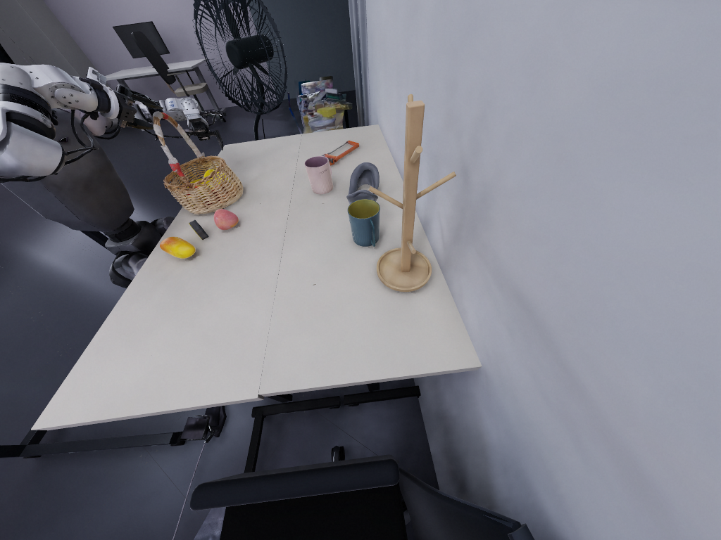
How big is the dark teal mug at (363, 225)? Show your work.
Physical size ~ 12.2 cm
Edges: (363, 199), (363, 246)
Size in pixels = 246 - 199 = 47 px
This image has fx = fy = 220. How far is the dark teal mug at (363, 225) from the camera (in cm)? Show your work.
Depth = focal length * physical size / size in pixels = 220 * 12.2 / 47 = 57.1 cm
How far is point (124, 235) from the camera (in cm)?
73.9
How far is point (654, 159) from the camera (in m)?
0.13
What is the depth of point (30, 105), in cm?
38.3
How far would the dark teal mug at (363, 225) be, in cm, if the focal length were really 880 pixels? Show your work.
Depth = focal length * physical size / size in pixels = 880 * 12.2 / 47 = 228.4 cm
